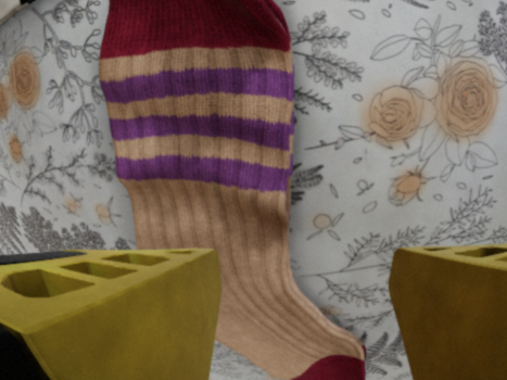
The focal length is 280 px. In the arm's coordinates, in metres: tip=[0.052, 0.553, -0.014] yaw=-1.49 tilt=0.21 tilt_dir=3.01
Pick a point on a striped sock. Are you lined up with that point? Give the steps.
Striped sock: pixel (172, 57)
Going straight down, the gripper lands at: (304, 173)
Gap right in the picture ≈ -0.055 m
Gap up in the picture ≈ 0.056 m
Picture right, in the arm's axes = (cos(yaw), sin(yaw)) = (cos(-1.49), sin(-1.49)) = (0.081, -0.997)
Picture up, in the arm's axes = (-sin(yaw), cos(yaw)) = (0.997, 0.081)
Move = gap right · picture right + gap up · picture up = -0.055 · (0.081, -0.997) + 0.056 · (0.997, 0.081) = (0.051, 0.059) m
New position = tip + move = (0.052, 0.553) + (0.051, 0.059) = (0.103, 0.612) m
Distance to move = √(0.051² + 0.059²) = 0.078 m
Lined up (within 0.02 m)? 0.078 ≥ 0.02, so no
